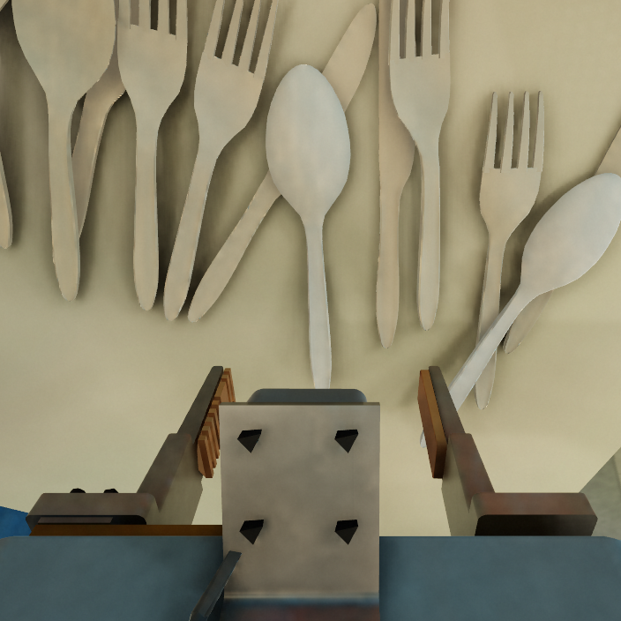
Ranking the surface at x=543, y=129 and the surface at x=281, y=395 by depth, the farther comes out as the surface at x=543, y=129.
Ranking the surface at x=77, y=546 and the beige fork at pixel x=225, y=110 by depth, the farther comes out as the beige fork at pixel x=225, y=110.
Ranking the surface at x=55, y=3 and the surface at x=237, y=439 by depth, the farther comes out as the surface at x=55, y=3.
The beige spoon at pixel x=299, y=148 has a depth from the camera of 19 cm.
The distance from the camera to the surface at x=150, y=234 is 22 cm.
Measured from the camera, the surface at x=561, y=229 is 19 cm away.
